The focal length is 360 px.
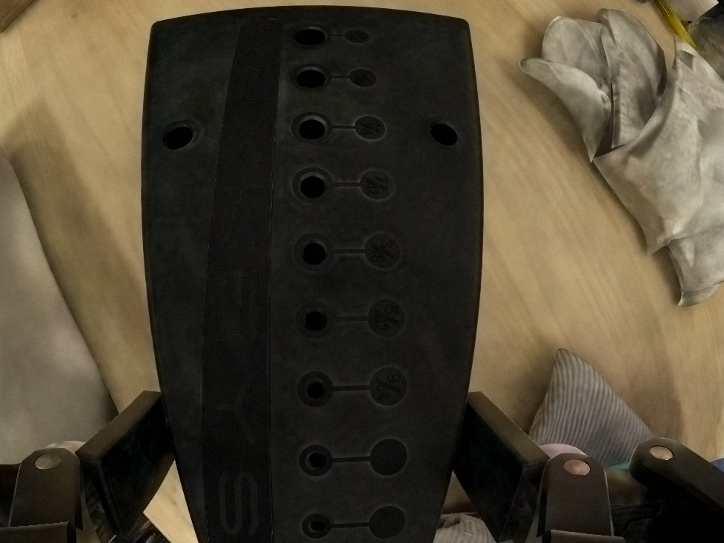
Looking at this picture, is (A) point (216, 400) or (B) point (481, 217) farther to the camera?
(B) point (481, 217)

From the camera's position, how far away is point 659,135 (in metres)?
0.130

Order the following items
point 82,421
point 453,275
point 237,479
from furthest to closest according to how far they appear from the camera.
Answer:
1. point 82,421
2. point 453,275
3. point 237,479

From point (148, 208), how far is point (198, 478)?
0.070 m

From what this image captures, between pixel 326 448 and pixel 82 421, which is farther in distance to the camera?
pixel 82 421

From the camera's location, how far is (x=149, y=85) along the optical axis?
0.311ft

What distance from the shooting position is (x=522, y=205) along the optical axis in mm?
170

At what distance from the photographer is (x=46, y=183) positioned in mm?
144

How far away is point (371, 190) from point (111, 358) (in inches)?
6.01

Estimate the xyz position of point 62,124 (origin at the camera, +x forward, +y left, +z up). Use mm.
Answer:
(145, 170, 88)

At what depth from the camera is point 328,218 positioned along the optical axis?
0.290 feet

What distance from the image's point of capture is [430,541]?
0.069m

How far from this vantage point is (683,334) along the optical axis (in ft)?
0.600

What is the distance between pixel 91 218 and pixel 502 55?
24.1cm

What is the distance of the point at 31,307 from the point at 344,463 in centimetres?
16.1

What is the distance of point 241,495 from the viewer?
0.221 ft

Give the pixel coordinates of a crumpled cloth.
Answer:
[709, 172]

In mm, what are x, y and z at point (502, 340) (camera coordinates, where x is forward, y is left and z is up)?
(167, -69, -33)
